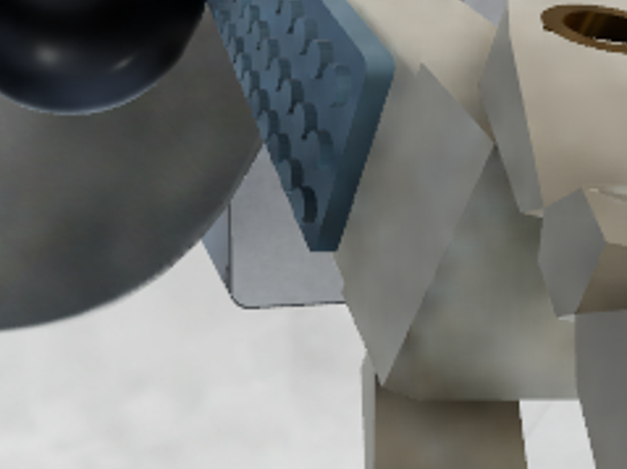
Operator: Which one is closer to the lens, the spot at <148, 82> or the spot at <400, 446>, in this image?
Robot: spot at <400, 446>
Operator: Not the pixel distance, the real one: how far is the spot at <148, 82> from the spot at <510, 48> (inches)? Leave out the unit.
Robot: 2.5
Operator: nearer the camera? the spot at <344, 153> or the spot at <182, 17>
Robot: spot at <344, 153>
